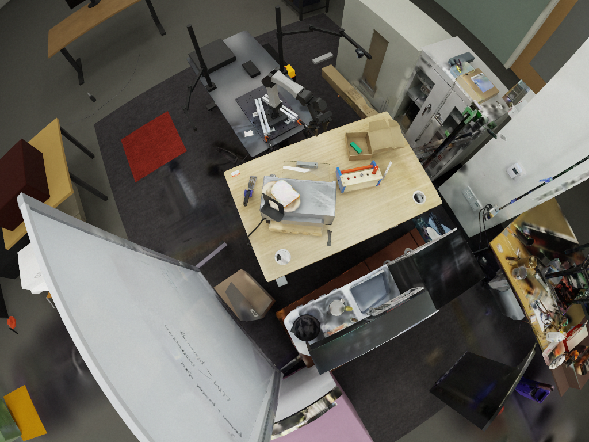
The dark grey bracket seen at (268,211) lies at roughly 1.56 m from the camera.
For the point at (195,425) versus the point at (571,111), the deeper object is the point at (571,111).
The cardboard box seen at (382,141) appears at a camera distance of 1.84 m.
